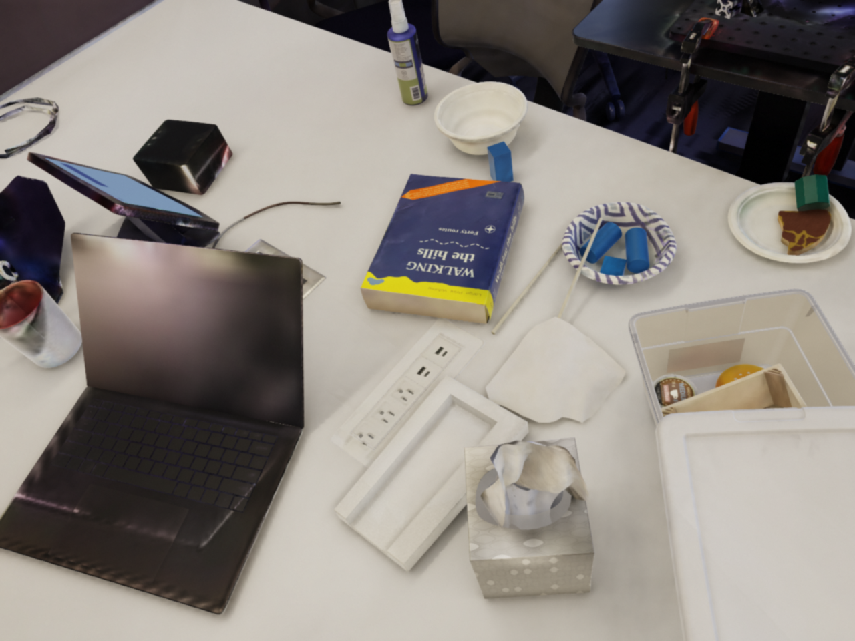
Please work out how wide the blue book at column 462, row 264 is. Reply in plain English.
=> The real-world width of the blue book at column 462, row 264 is close to 18.7 cm.
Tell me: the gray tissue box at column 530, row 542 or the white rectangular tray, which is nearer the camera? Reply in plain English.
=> Weighing the gray tissue box at column 530, row 542 against the white rectangular tray for camera distance, the nearer is the gray tissue box.
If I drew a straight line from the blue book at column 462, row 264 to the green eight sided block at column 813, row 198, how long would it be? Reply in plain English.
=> The actual distance between the blue book at column 462, row 264 and the green eight sided block at column 813, row 198 is close to 48.1 cm.
